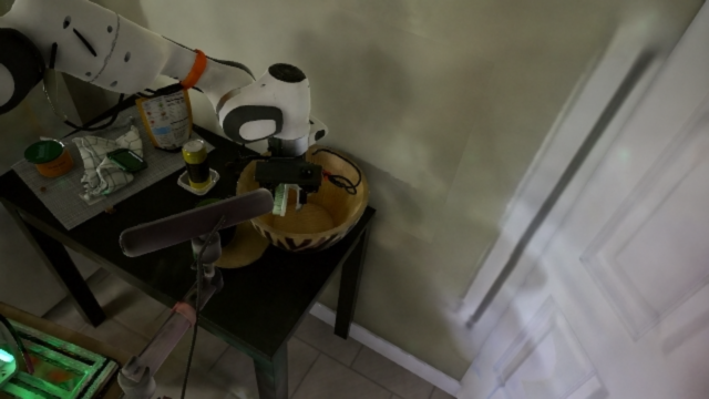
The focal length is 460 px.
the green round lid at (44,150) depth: 1212 mm
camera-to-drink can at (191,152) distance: 1149 mm
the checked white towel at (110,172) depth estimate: 1212 mm
